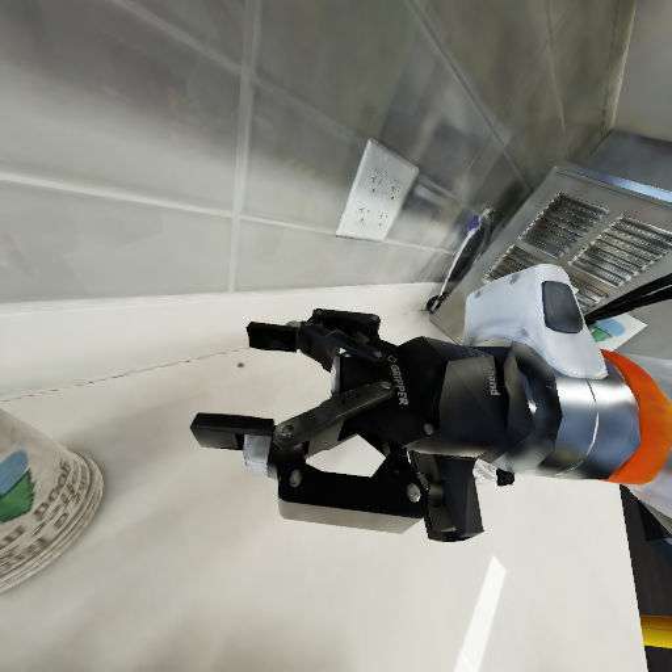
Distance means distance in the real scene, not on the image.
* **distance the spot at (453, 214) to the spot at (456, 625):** 63.9 cm
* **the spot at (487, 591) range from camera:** 24.8 cm
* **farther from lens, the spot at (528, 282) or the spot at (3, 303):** the spot at (3, 303)
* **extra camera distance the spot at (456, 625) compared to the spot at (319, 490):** 13.6 cm
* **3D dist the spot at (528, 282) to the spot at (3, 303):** 39.8 cm
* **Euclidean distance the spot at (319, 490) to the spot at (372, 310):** 50.4 cm
